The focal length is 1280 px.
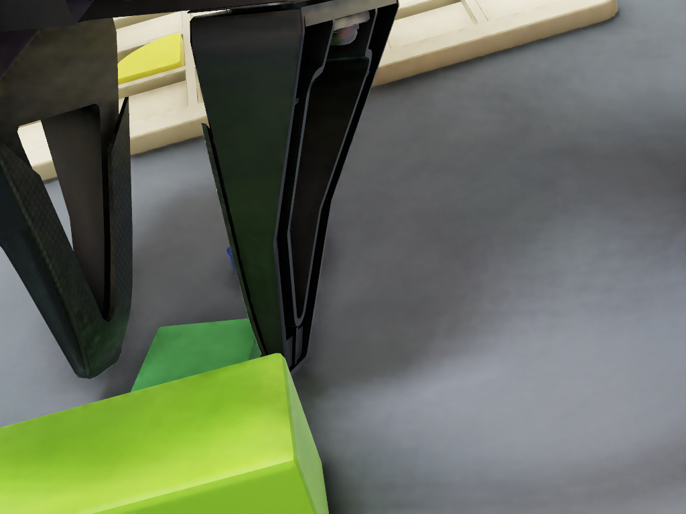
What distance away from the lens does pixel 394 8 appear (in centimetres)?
27.5

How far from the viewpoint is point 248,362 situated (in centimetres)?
23.1

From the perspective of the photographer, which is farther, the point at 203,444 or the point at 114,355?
the point at 114,355

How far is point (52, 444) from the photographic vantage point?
0.226m

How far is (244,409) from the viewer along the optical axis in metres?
0.221

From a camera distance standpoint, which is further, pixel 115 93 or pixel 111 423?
pixel 115 93

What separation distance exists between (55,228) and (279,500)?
83 millimetres

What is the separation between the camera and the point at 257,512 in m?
0.212

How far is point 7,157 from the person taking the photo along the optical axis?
24.6 centimetres

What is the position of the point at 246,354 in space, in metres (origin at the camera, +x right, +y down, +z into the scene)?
(-0.021, 0.021, 0.274)

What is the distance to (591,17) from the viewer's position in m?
0.371

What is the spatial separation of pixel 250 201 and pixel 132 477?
0.056 metres

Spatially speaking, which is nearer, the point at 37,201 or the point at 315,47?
the point at 315,47

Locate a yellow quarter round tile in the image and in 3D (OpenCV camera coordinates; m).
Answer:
(142, 62), at (-0.064, -0.062, 0.411)

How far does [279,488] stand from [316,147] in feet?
0.279

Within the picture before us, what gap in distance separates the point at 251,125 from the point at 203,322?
0.073 meters

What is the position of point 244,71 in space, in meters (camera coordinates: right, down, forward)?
(-0.017, -0.032, 0.221)

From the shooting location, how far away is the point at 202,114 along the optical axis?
0.373 m
